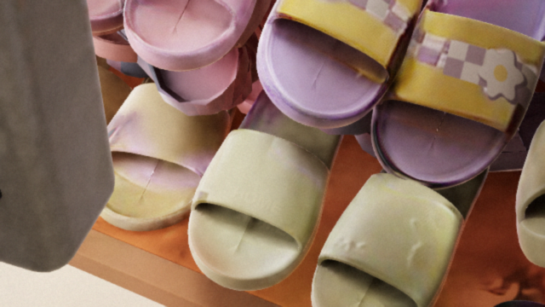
Estimate the camera's range to pixel (387, 73). Answer in centimetres.
=> 68.1 cm
Tell me how much more distant pixel (364, 47) is than pixel (87, 127). Answer in centimetres.
=> 12.7 cm
What depth would a depth sensor at the camera report for pixel (387, 256) (centimetres)?
=> 65.3 cm
Give the depth of pixel (396, 90) relative to the camera. Answer in centimetres.
=> 67.6 cm
What is the distance between the camera and pixel (98, 7) (centimetres)?
=> 72.1 cm
What's the z-distance of pixel (511, 90) from the camera (centimetres)?
=> 66.3 cm
